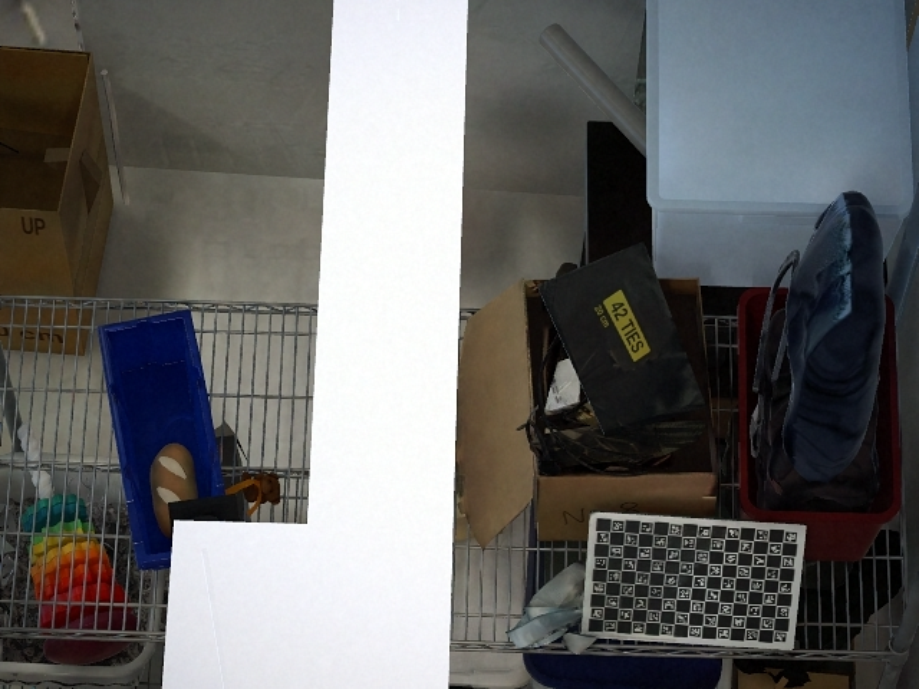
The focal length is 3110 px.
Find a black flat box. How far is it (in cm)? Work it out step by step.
Position in the image: (600, 313)
Edge pixels: (573, 364), (674, 324)
Span in the image = √((674 - 573)² + (364 - 324)²) = 109 px
True span ≈ 15.1 cm
Depth = focal length × true span / span in the image = 3110 × 15.1 / 109 = 430.8 cm
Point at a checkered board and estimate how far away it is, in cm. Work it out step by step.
Position in the image: (628, 590)
Edge pixels: (585, 573), (799, 586)
Span in the image = √((799 - 585)² + (586 - 573)²) = 214 px
True span ≈ 29.7 cm
Depth = focal length × true span / span in the image = 3110 × 29.7 / 214 = 431.6 cm
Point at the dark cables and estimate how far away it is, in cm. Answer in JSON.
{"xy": [579, 439], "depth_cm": 426.3}
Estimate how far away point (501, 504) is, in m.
4.37
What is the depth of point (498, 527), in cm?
437.0
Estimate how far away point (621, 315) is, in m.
4.32
